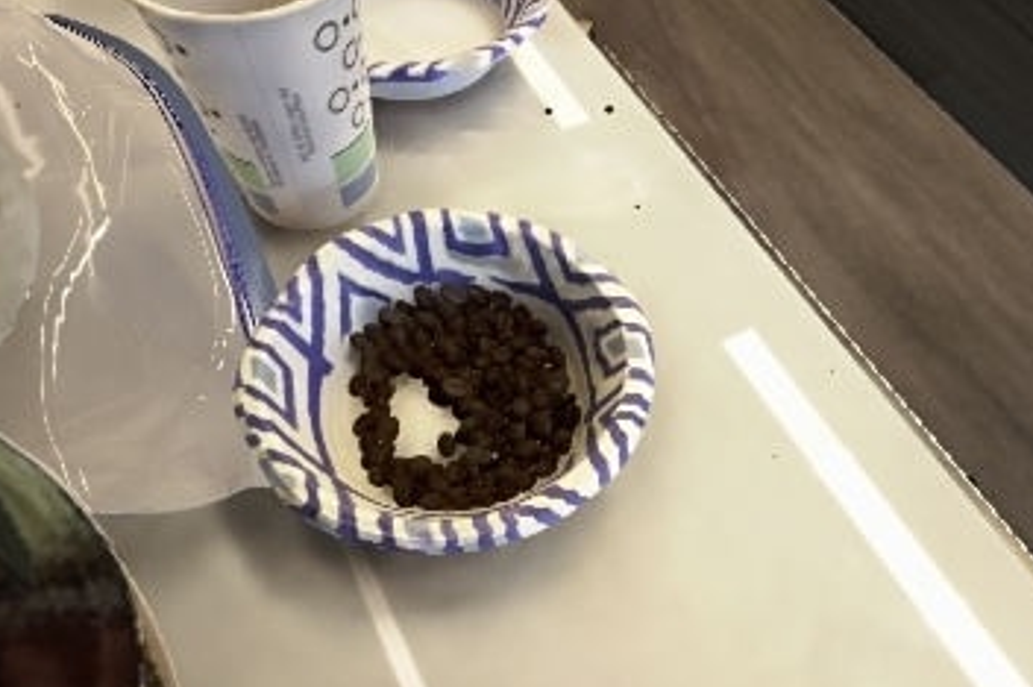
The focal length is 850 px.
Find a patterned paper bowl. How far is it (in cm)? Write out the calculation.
Location: (280, 394)
Edges: (308, 520), (582, 246)
Apparent span = √((582 - 308)² + (520 - 246)²) = 387 px
True span ≈ 14.9 cm
Depth = focal length · true span / apparent span = 850 · 14.9 / 387 = 32.7 cm
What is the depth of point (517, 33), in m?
0.412
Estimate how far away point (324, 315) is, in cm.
33.7
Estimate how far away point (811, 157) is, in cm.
168.9
